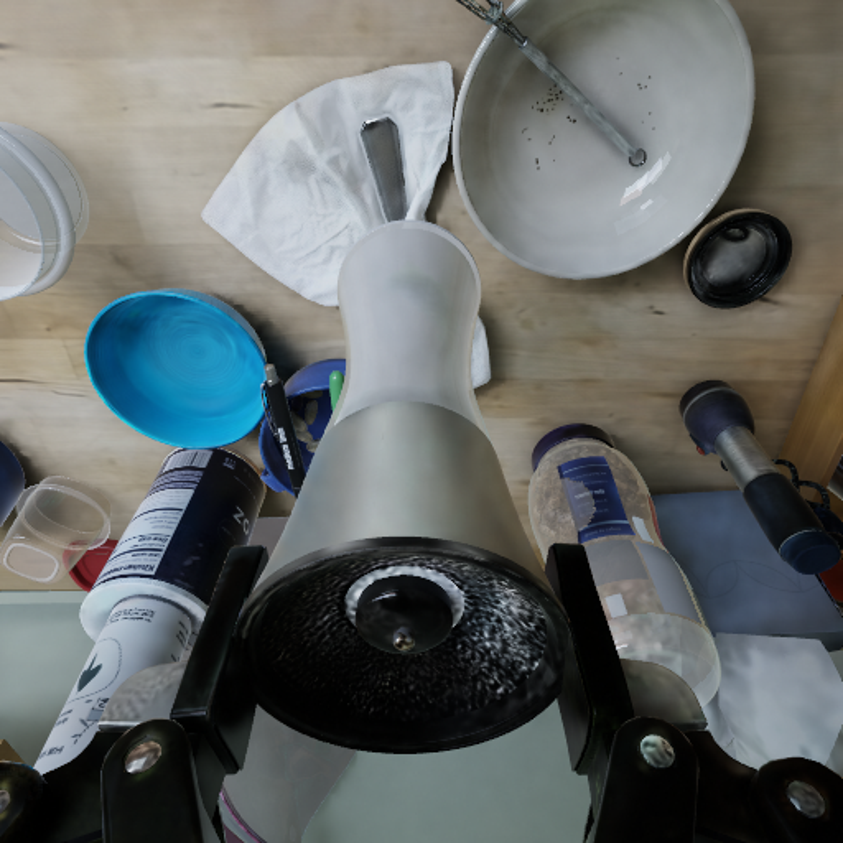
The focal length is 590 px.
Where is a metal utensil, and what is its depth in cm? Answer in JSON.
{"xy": [387, 178], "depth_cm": 34.4}
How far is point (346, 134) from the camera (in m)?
0.33
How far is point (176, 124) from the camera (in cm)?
33.4
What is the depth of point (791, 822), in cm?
7.8
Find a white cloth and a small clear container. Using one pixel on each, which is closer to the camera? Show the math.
White cloth: pixel (292, 190), depth ≈ 35.2 cm
Small clear container: pixel (35, 554), depth ≈ 44.7 cm
Compare the depths: 35.2 < 44.7
Closer: white cloth
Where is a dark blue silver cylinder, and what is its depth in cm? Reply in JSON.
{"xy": [717, 427], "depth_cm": 39.5}
